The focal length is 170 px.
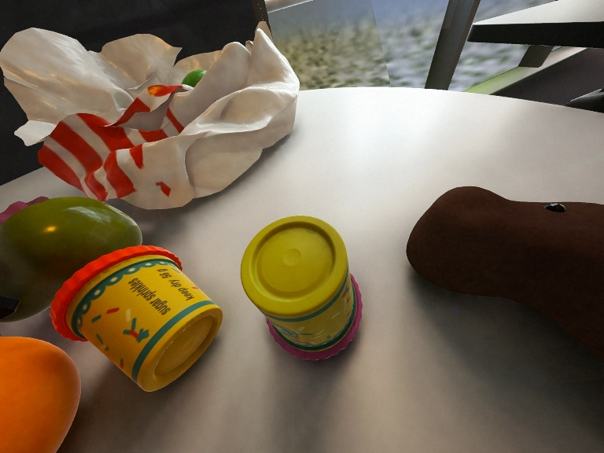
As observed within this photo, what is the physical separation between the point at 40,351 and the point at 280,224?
0.119 metres

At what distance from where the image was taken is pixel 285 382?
80 mm

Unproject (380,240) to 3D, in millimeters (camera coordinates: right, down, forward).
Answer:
(52, 9, 117)

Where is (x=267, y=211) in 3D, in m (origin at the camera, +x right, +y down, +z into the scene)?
(-0.030, -0.013, 0.156)

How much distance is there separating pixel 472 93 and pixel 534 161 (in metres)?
0.154

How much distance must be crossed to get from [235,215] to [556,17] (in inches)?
16.23

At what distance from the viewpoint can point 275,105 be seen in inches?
8.03

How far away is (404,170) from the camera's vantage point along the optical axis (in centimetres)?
15.6

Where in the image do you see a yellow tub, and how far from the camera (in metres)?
(123,314), 0.072 metres

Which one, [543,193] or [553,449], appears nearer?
[553,449]

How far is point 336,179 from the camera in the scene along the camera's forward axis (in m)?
0.166

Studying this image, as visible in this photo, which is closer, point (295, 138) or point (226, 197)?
point (226, 197)

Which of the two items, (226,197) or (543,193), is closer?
(543,193)

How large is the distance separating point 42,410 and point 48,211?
10.1 centimetres

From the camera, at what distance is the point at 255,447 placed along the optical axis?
0.228 ft

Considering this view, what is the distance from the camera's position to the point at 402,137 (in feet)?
0.626

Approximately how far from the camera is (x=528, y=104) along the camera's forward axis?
0.185 m

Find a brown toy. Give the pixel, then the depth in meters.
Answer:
(543,268), 0.057 meters

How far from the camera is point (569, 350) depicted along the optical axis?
0.070 meters
